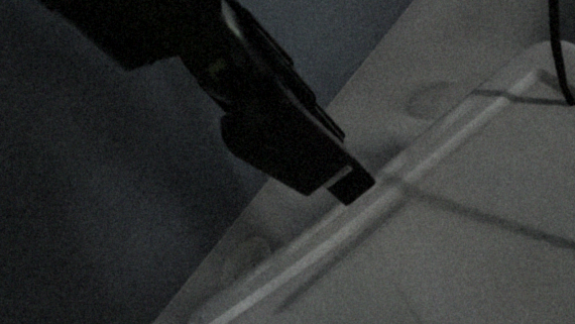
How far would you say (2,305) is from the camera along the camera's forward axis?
0.474 m

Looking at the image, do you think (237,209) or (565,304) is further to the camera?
(237,209)

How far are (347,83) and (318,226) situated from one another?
334mm

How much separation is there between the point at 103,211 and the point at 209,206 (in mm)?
125

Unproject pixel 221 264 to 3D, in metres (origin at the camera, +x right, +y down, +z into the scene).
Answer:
(-0.084, 0.131, 0.551)

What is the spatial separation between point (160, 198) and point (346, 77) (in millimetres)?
294

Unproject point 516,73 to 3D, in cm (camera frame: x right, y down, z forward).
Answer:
(14.3, -5.5, 26.2)

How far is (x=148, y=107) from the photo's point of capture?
1.572 feet

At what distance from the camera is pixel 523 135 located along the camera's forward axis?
243mm

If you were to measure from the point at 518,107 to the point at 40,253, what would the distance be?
1.579 feet

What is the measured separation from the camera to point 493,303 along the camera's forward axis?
20.7 centimetres

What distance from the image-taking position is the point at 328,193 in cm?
49.9

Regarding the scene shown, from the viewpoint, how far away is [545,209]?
0.703 ft

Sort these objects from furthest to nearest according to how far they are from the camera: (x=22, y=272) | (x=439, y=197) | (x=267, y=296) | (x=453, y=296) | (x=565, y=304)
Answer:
(x=22, y=272) > (x=267, y=296) > (x=439, y=197) > (x=453, y=296) > (x=565, y=304)

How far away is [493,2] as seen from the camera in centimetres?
50.0

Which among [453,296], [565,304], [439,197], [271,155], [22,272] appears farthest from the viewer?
[22,272]

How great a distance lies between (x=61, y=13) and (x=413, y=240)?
0.214 metres

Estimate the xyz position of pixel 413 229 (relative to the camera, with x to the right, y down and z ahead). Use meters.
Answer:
(0.078, 0.042, 0.263)

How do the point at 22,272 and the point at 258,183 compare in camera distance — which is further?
the point at 258,183

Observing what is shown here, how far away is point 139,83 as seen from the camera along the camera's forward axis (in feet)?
1.529

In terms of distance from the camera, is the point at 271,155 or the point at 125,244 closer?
the point at 271,155

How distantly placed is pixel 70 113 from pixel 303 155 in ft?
1.192

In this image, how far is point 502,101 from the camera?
26.1 centimetres
